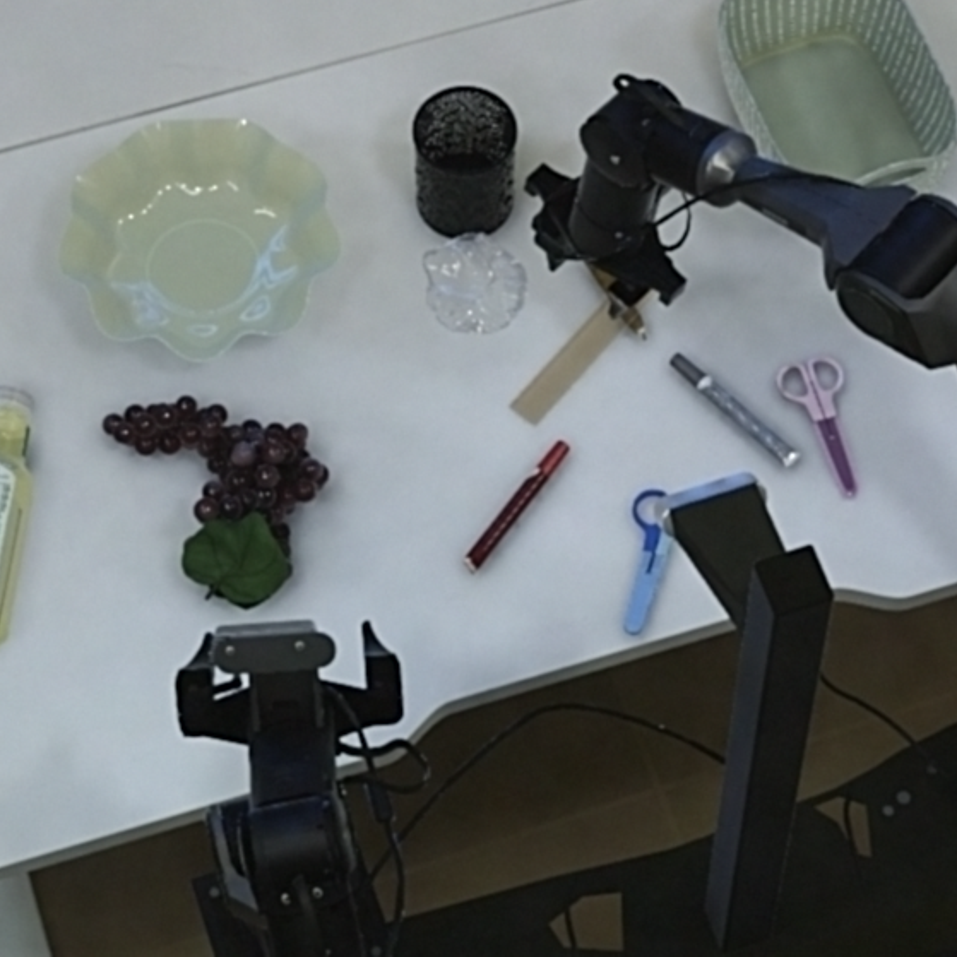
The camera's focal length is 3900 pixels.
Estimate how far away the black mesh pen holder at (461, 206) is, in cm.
308.9
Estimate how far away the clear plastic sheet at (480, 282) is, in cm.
308.9
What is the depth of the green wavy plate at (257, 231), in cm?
307.1
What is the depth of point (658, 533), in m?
2.999
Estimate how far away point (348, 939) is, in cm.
246.3
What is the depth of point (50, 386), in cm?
305.9
